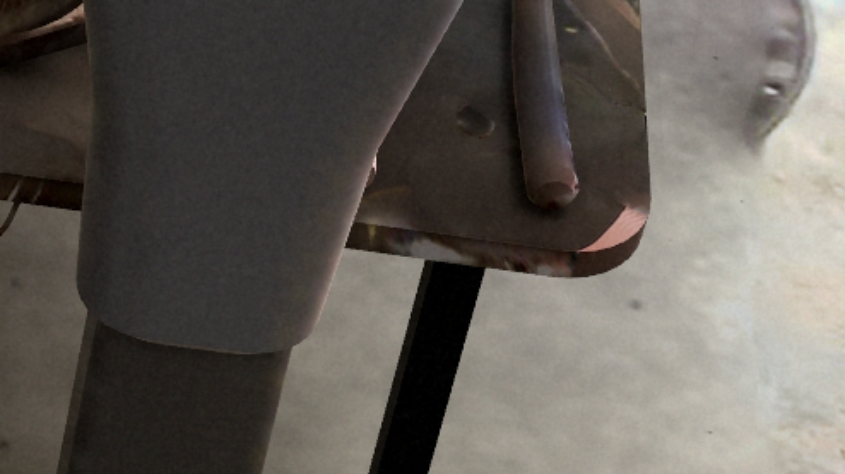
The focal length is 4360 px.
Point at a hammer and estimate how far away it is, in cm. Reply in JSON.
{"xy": [536, 86], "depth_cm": 298.2}
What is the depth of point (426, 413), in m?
3.42
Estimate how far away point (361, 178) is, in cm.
254.8
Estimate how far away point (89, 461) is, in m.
2.70
